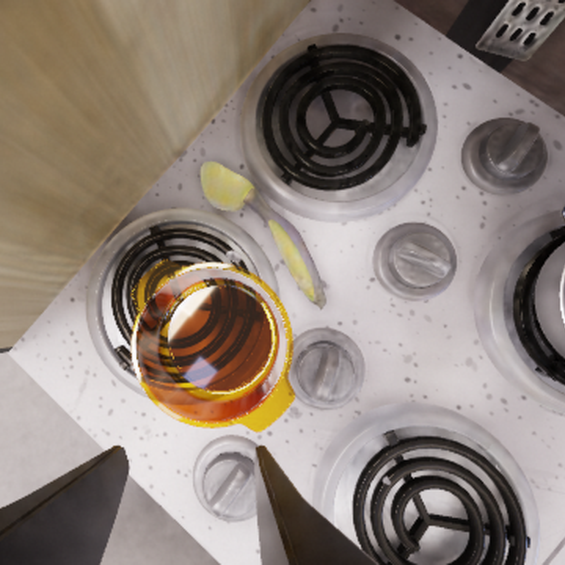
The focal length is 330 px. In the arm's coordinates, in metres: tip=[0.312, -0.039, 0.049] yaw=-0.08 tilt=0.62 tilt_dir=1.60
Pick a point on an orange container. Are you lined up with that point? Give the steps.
Orange container: pixel (225, 328)
Spot straight below the gripper: (227, 382)
Error right in the image ≈ -0.002 m
Error up in the image ≈ 0.033 m
Image right, in the arm's axes = (cos(yaw), sin(yaw)) = (cos(-0.08), sin(-0.08)) = (0.997, -0.080)
Image up, in the arm's axes = (-sin(yaw), cos(yaw)) = (0.080, 0.997)
Move = error right × image right + error up × image up = -0.002 × (0.997, -0.080) + 0.033 × (0.080, 0.997) = (0.001, 0.033) m
Goal = tip + move = (0.312, -0.039) + (0.001, 0.033) = (0.313, -0.006) m
Distance to move = √(0.001² + 0.033²) = 0.033 m
Lined up (within 0.02 m)? 0.033 ≥ 0.02, so no
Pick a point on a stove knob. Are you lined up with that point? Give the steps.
Stove knob: pixel (503, 162)
Spot straight below the gripper: (227, 382)
Error right in the image ≈ 0.175 m
Error up in the image ≈ 0.139 m
Image right, in the arm's axes = (cos(yaw), sin(yaw)) = (cos(-0.08), sin(-0.08)) = (0.997, -0.080)
Image up, in the arm's axes = (-sin(yaw), cos(yaw)) = (0.080, 0.997)
Move = error right × image right + error up × image up = 0.175 × (0.997, -0.080) + 0.139 × (0.080, 0.997) = (0.186, 0.125) m
Goal = tip + move = (0.312, -0.039) + (0.186, 0.125) = (0.498, 0.086) m
Distance to move = √(0.186² + 0.125²) = 0.224 m
Lined up (within 0.02 m)? 0.224 ≥ 0.02, so no
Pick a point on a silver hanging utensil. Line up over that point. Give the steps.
Silver hanging utensil: pixel (539, 40)
Spot straight below the gripper: (227, 382)
Error right in the image ≈ 0.176 m
Error up in the image ≈ 0.196 m
Image right, in the arm's axes = (cos(yaw), sin(yaw)) = (cos(-0.08), sin(-0.08)) = (0.997, -0.080)
Image up, in the arm's axes = (-sin(yaw), cos(yaw)) = (0.080, 0.997)
Move = error right × image right + error up × image up = 0.176 × (0.997, -0.080) + 0.196 × (0.080, 0.997) = (0.191, 0.181) m
Goal = tip + move = (0.312, -0.039) + (0.191, 0.181) = (0.503, 0.142) m
Distance to move = √(0.191² + 0.181²) = 0.263 m
Already lined up (within 0.02 m)? 0.263 ≥ 0.02, so no
